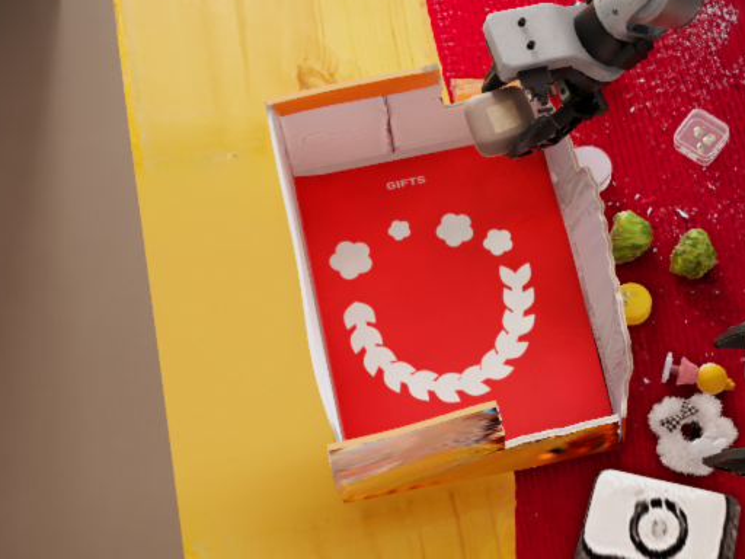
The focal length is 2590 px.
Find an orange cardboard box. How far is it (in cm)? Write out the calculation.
Position in the image: (504, 373)
Endpoints: (417, 68), (493, 474)
Apparent size = √((493 − 417)² + (474 − 68)²) = 413 px
True size ≈ 31.5 cm
Depth = focal length × true size / apparent size = 2590 × 31.5 / 413 = 197.5 cm
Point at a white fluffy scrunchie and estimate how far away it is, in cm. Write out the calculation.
Position in the image: (702, 414)
Endpoints: (657, 453), (719, 416)
Apparent size = √((719 − 657)² + (453 − 416)²) = 72 px
True size ≈ 5.6 cm
Depth = focal length × true size / apparent size = 2590 × 5.6 / 72 = 201.4 cm
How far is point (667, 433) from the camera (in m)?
1.96
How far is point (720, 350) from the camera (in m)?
2.00
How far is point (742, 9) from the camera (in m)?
2.13
